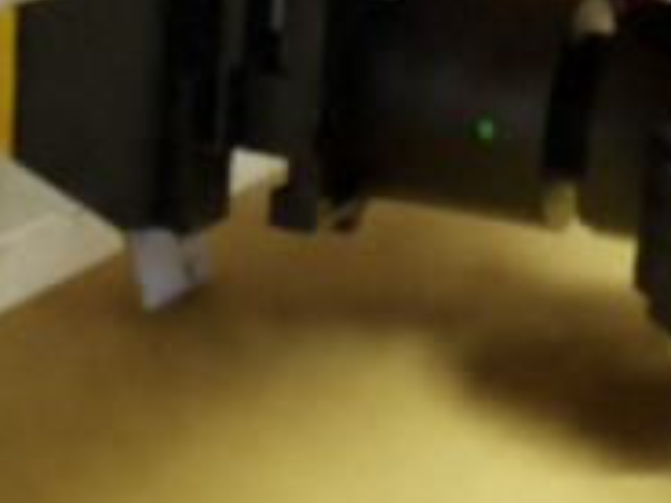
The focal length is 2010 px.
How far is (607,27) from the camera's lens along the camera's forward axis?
1.564ft

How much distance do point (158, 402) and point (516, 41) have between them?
113 mm

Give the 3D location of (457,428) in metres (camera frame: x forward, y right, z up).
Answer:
(0.435, 0.026, -0.038)

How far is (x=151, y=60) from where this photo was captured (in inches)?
17.28

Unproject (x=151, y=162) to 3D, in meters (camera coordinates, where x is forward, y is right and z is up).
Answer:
(0.447, -0.041, 0.020)

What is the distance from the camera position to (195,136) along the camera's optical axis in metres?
0.445

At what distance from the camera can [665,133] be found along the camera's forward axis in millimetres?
401

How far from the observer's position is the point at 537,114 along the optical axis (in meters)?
0.442

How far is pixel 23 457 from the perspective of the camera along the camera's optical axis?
16.51 inches

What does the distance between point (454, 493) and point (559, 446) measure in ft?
0.116

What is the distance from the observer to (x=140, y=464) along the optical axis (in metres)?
0.415

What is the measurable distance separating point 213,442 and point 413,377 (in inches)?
2.41

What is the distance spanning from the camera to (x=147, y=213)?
0.450 m

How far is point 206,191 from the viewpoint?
0.451 metres

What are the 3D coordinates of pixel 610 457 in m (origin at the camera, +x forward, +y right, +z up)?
(0.418, 0.057, -0.043)
